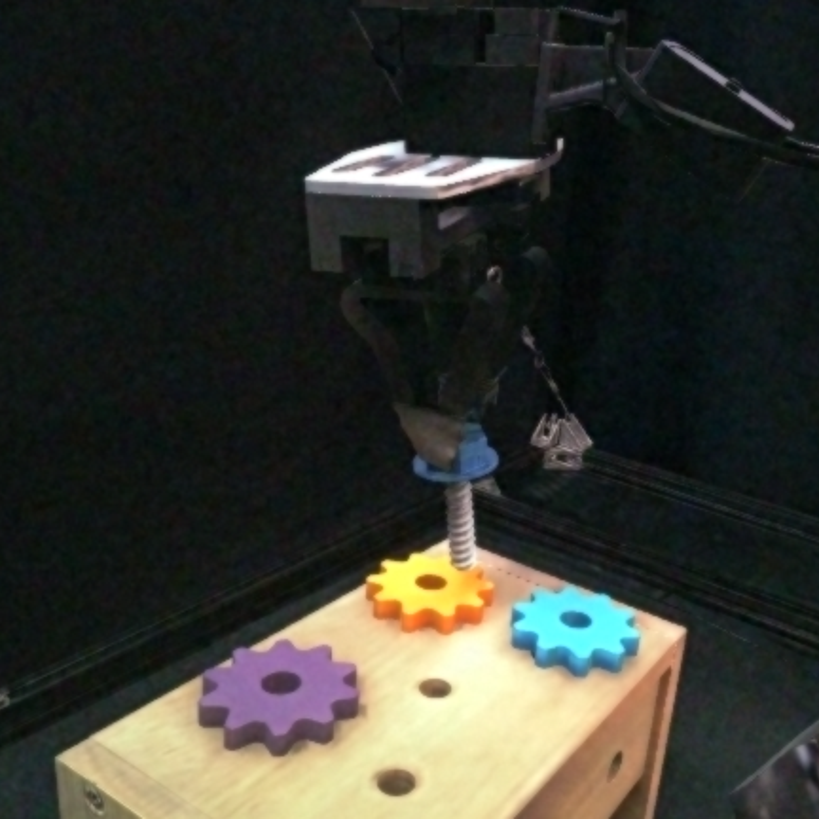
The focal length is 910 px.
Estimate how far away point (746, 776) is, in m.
0.498
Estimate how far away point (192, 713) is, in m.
0.304
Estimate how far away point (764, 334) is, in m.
0.808
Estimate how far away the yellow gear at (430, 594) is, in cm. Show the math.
True size ≈ 5.3 cm
Edge pixels: (366, 591), (492, 597)
Size in pixels = √((492 - 366)² + (597 - 591)²) = 126 px
Depth = focal length × true size / size in pixels = 910 × 5.3 / 126 = 38.3 cm
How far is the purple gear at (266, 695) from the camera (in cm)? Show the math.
True size ≈ 5.3 cm
Edge pixels: (202, 687), (357, 707)
Size in pixels = √((357 - 202)² + (707 - 687)²) = 156 px
Depth = focal length × true size / size in pixels = 910 × 5.3 / 156 = 30.9 cm
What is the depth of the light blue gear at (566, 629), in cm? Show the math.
True size ≈ 5.2 cm
Edge pixels: (511, 618), (638, 645)
Size in pixels = √((638 - 511)² + (645 - 618)²) = 130 px
Depth = focal length × true size / size in pixels = 910 × 5.2 / 130 = 36.4 cm
